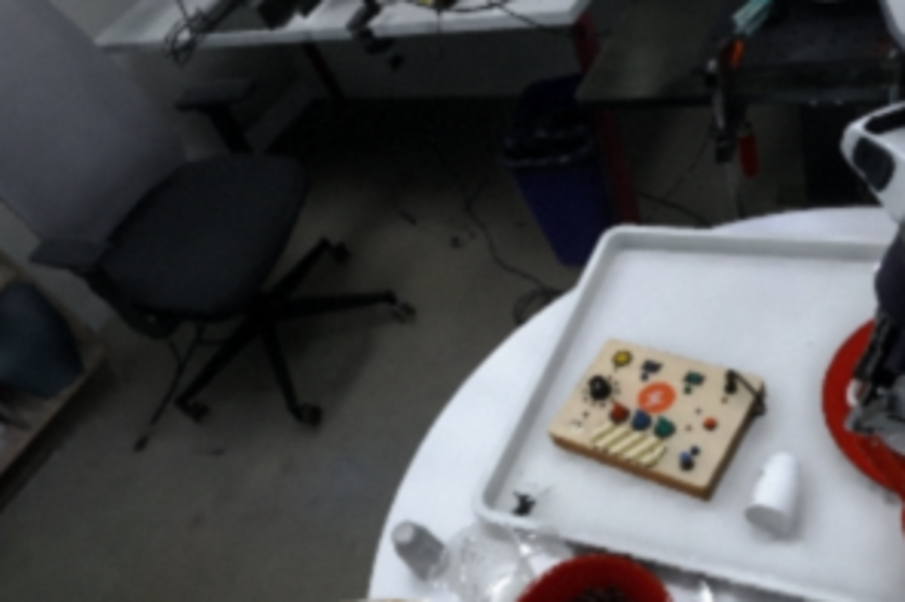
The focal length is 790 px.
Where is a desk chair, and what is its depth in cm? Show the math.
Location: (181, 270)
Opposite edges: (53, 268), (242, 79)
Apparent size = sqrt((242 - 53)**2 + (268 - 79)**2) = 267 px
Actual size ~ 67.9 cm
Depth = focal length * actual size / apparent size = 790 * 67.9 / 267 = 200.9 cm
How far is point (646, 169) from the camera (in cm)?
236.3
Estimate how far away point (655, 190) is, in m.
2.289
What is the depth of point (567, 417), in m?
0.876
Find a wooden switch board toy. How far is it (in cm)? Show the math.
Location: (603, 423)
Opposite edges: (578, 384), (739, 443)
Apparent size = sqrt((739 - 578)**2 + (443 - 384)**2) = 171 px
Actual size ~ 19.5 cm
Depth = focal length * actual size / apparent size = 790 * 19.5 / 171 = 90.1 cm
